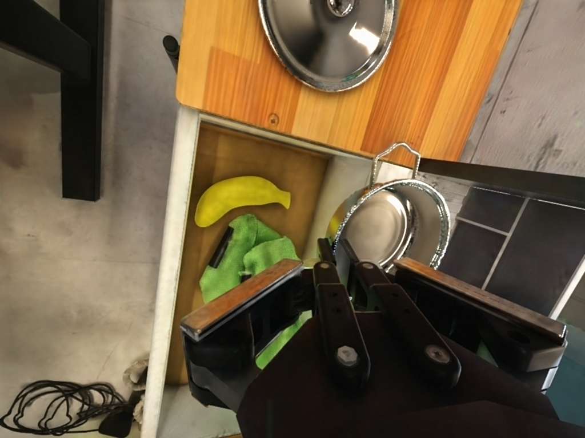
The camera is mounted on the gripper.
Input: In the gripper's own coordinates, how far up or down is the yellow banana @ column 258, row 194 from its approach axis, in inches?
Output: The gripper should go 0.8 in up.
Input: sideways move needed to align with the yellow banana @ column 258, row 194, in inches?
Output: 2.3 in left, approximately.
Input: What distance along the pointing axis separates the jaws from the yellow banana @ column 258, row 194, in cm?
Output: About 8.3 cm.
